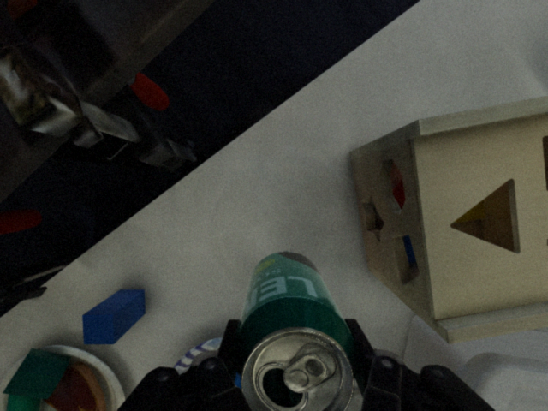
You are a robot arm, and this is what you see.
[request] From fingertips to the green block located at column 32, row 375, what's the distance? Tell me briefly.
[reply] That's about 29.3 cm.
[request] From fingertips to the blue block located at column 120, row 309, what's the distance? Tell me briefly.
[reply] That's about 18.9 cm.
